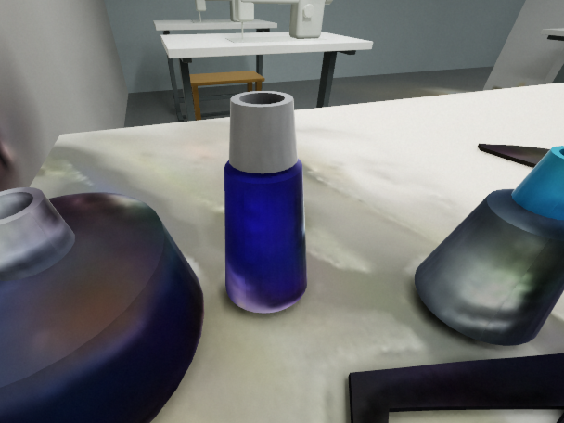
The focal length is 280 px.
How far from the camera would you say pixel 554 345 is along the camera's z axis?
0.180m

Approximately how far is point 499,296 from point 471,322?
23 millimetres

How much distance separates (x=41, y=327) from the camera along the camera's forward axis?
0.299 feet

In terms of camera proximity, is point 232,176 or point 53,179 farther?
point 53,179

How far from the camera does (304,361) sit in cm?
15.8

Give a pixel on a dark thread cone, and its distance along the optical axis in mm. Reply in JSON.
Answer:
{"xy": [525, 235], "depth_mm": 143}

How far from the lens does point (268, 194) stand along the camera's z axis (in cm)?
12.5

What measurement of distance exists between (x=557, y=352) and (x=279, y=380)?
16.3 centimetres

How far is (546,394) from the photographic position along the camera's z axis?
152mm

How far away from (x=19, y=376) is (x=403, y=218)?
27.6 centimetres

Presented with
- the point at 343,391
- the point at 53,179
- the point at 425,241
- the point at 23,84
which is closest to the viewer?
the point at 343,391

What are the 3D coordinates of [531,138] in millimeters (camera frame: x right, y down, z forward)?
(366, -109, 445)

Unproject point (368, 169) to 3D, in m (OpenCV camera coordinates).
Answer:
(0.102, -0.051, 0.342)

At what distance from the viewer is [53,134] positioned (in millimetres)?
843

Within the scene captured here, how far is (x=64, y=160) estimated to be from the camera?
0.318m

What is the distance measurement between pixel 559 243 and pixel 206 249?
20.6 centimetres

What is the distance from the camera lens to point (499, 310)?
6.34 inches

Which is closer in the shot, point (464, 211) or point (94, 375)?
point (94, 375)

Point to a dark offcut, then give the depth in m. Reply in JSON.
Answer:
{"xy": [512, 153], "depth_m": 0.384}

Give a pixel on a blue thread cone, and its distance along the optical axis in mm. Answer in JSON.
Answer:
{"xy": [254, 233], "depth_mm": 137}
